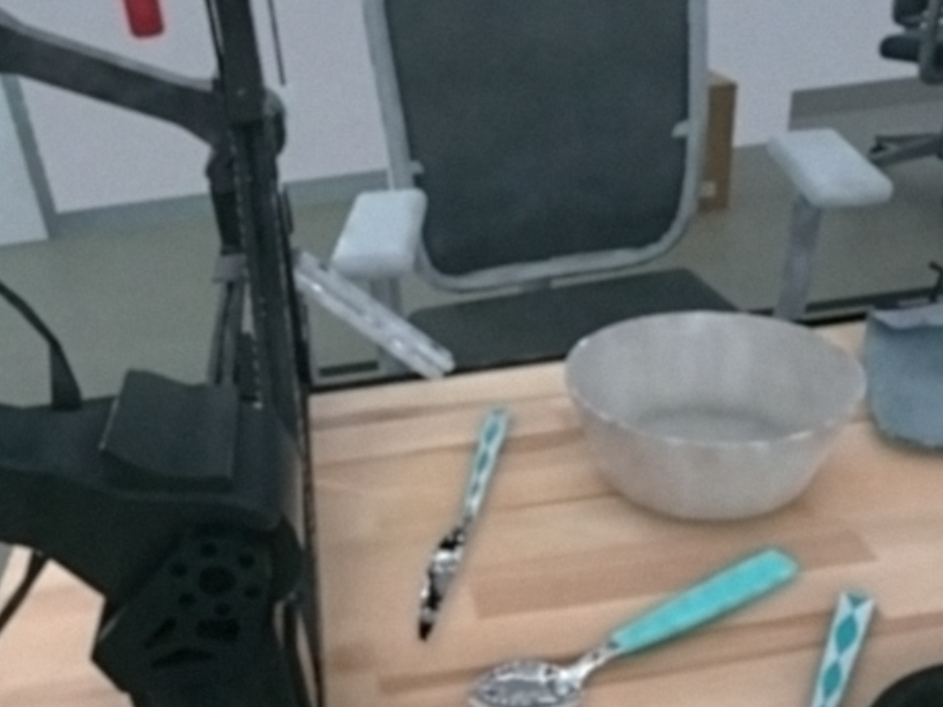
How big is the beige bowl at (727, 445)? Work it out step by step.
True size: about 14.3 cm
Edges: (578, 415), (851, 415)
Size in pixels = 851 - 578 = 273 px
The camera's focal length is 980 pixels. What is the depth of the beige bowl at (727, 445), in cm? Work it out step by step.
Depth = focal length * true size / size in pixels = 980 * 14.3 / 273 = 51.3 cm
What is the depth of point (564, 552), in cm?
55.2
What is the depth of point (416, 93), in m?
1.413
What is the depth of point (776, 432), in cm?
62.6
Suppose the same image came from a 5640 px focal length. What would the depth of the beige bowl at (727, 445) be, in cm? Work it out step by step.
Depth = focal length * true size / size in pixels = 5640 * 14.3 / 273 = 295.4 cm
